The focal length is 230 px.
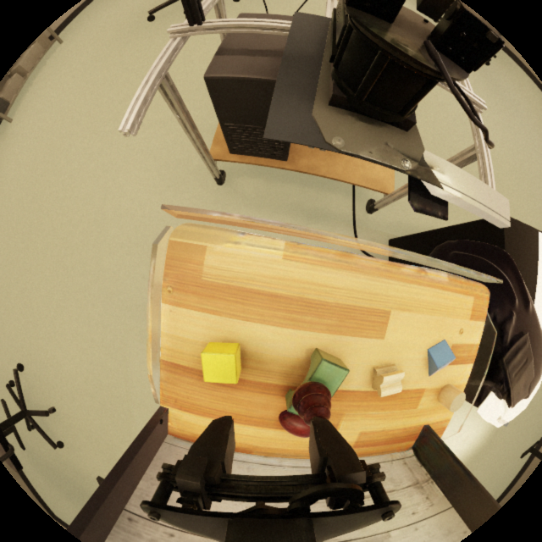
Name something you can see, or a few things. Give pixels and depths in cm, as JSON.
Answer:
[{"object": "blue triangular block", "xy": [443, 358], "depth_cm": 19.0}, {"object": "beige cross-shaped block", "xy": [391, 380], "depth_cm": 18.0}, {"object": "beige round block", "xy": [457, 397], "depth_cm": 17.7}, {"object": "yellow cube", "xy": [227, 367], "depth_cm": 17.4}, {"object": "green arch block", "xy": [324, 362], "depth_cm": 17.4}, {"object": "dark red toy tree", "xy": [319, 397], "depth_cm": 15.2}]

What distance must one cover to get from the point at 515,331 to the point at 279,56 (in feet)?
2.09

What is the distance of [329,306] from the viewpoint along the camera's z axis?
203 millimetres

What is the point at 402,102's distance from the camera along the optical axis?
0.421 feet

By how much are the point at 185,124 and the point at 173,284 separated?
341 millimetres

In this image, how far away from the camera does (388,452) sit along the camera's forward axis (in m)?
0.21

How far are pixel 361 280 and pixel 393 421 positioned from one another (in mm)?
185

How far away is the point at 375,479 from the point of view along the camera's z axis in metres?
0.06

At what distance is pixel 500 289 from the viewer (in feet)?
0.81

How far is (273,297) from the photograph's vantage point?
0.20 meters

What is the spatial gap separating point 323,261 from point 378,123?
0.15m

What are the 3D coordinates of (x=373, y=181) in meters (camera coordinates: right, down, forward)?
(0.291, -0.253, 0.566)

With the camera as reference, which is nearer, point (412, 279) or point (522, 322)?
point (412, 279)

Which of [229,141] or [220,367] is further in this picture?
[229,141]

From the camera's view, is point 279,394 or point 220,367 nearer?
point 220,367

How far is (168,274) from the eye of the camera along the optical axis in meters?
0.20

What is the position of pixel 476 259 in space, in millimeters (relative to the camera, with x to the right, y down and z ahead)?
(384, -21, 303)

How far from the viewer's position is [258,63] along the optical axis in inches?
10.26
